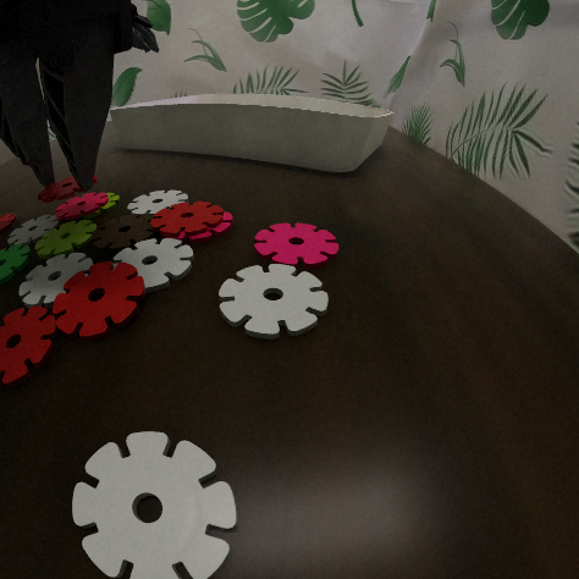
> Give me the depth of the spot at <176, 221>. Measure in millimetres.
121 mm
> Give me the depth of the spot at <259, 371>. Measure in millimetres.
72 mm
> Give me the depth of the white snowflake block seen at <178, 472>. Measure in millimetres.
49 mm
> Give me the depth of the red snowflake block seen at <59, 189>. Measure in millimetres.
114 mm
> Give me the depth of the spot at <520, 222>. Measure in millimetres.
162 mm
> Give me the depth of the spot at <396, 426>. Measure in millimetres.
60 mm
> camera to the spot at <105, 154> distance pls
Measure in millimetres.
250 mm
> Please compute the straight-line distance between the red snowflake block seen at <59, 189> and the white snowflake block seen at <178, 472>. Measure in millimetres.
135 mm
